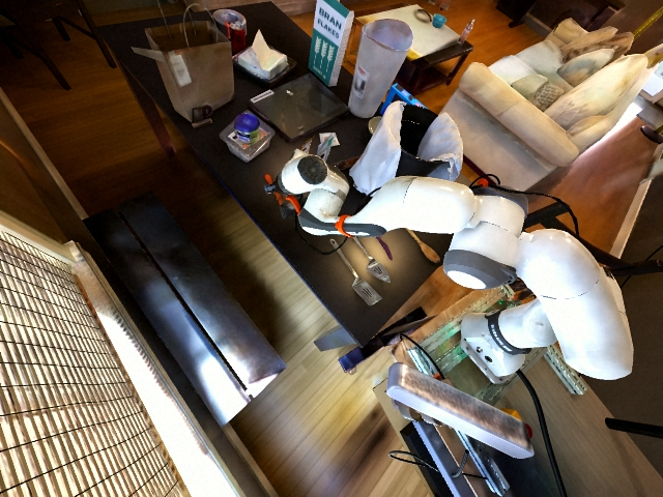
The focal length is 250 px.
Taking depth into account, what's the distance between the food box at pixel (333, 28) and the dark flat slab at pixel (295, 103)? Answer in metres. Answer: 0.343
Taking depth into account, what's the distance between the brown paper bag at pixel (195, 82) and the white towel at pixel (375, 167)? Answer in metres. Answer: 0.708
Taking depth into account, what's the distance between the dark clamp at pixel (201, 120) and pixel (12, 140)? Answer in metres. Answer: 1.097
